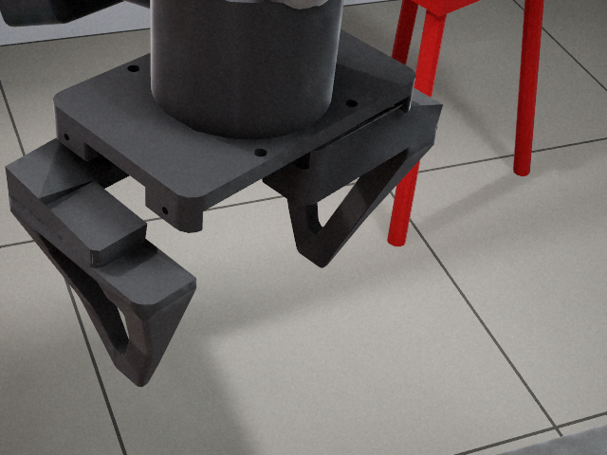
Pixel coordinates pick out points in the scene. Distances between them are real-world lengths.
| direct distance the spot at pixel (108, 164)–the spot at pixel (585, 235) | 1.7m |
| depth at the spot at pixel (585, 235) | 1.9m |
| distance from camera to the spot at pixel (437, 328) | 1.7m |
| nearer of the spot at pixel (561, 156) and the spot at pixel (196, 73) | The spot at pixel (196, 73) |
